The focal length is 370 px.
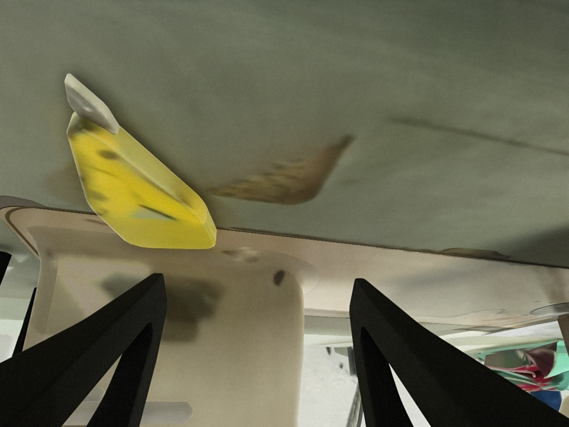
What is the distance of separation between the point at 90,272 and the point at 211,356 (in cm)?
7.3

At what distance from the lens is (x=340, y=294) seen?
277 mm

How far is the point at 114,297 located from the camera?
0.179m

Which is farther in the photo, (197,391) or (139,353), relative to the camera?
(197,391)

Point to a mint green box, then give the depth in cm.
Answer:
(547, 350), 49.0 cm

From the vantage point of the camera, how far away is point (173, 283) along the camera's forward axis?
18.8 centimetres

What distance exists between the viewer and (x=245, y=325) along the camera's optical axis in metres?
0.193

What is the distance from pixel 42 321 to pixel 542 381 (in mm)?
626

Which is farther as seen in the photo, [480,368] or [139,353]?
[139,353]

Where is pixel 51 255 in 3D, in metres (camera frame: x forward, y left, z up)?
(0.176, 0.112, -0.020)

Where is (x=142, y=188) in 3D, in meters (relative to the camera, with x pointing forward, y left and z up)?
(0.122, 0.047, 0.008)

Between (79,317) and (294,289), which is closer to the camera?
(79,317)

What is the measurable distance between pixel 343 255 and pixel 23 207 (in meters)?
0.151

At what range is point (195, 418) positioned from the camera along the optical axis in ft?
0.561

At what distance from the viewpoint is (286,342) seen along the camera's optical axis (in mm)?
202

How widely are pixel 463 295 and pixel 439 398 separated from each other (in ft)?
0.809

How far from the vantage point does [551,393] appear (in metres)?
0.620

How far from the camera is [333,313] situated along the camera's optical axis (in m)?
0.341
